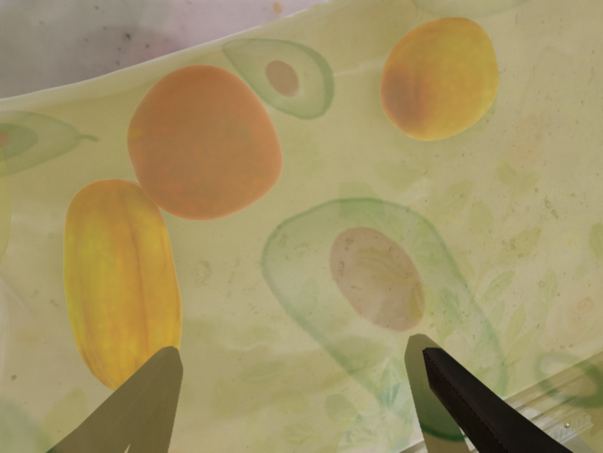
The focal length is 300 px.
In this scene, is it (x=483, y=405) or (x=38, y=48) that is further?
(x=38, y=48)

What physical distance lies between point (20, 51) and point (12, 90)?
20mm

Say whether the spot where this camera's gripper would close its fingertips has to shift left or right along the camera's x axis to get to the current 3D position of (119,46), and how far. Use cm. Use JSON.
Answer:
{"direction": "left", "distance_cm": 9.4}

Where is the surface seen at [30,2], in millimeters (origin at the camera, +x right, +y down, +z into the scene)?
(-130, -107, 143)

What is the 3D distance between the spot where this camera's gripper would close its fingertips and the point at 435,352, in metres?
0.043

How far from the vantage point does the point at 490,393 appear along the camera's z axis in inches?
2.69

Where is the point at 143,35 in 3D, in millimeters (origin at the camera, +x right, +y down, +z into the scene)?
(-84, -102, 159)

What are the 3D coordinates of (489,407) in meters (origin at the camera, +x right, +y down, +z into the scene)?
(0.040, 0.039, 0.064)

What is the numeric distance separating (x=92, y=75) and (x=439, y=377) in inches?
8.01

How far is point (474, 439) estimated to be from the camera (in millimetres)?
64

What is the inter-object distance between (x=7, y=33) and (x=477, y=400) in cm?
23.6

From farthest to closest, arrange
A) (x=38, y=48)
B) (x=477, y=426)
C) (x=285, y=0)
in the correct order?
(x=285, y=0), (x=38, y=48), (x=477, y=426)

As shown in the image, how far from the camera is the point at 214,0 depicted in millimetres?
165

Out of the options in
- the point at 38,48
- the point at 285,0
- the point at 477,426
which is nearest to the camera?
the point at 477,426

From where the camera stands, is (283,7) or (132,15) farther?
(283,7)

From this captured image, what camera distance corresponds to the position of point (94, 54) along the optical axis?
15.5 cm

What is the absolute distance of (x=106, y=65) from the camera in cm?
15.8

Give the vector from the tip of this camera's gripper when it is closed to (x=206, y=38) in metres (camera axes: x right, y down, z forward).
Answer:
(-0.052, -0.148, 0.071)

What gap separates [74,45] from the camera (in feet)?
0.498

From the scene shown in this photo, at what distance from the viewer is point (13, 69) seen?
147 mm

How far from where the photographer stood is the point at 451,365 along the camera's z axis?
78mm

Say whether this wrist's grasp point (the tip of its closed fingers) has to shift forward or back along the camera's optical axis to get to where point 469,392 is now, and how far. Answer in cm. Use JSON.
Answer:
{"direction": "back", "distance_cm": 2.9}

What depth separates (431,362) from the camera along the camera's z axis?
0.266ft
